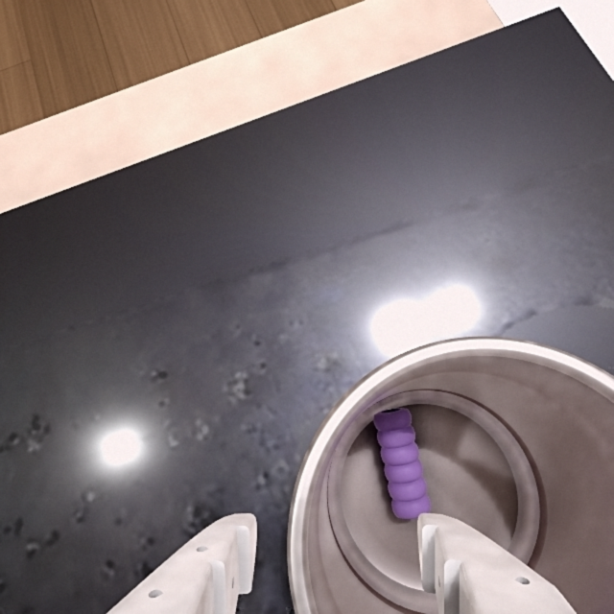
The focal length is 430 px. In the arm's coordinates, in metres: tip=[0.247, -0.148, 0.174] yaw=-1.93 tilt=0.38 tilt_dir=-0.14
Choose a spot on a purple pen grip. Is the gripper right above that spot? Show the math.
Purple pen grip: pixel (400, 448)
Going straight down, the gripper lands at: (339, 474)
Gap right in the picture ~ 0.023 m
Gap up in the picture ~ 0.011 m
Picture right, in the arm's axes = (cos(yaw), sin(yaw)) = (cos(-1.93), sin(-1.93)) = (-0.352, -0.936)
Picture up, in the arm's axes = (-sin(yaw), cos(yaw)) = (0.936, -0.352)
Move = gap right * picture right + gap up * picture up = 0.023 * (-0.352, -0.936) + 0.011 * (0.936, -0.352) = (0.002, -0.025) m
Target = tip + move = (0.247, -0.148) + (0.002, -0.025) = (0.249, -0.173) m
Length of the move = sqrt(0.002**2 + (-0.025)**2) = 0.025 m
Lined up (within 0.02 m)? 0.025 >= 0.02, so no
